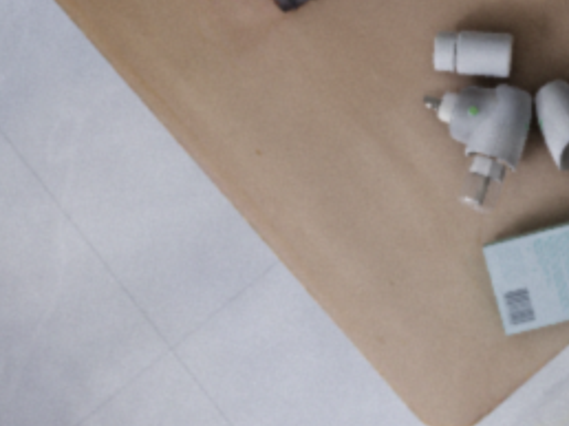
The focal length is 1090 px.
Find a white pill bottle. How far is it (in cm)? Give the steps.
Location: (486, 56)
Opposite edges: (454, 51), (511, 55)
Apparent span = √((511 − 454)² + (55 − 51)²) = 57 px
Real span ≈ 4.3 cm
Depth = focal length × real span / apparent span = 1090 × 4.3 / 57 = 82.2 cm
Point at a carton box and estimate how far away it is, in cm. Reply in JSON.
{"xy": [561, 277], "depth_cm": 82.4}
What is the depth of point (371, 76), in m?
0.866
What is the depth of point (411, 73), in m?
0.863
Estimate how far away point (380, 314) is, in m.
0.874
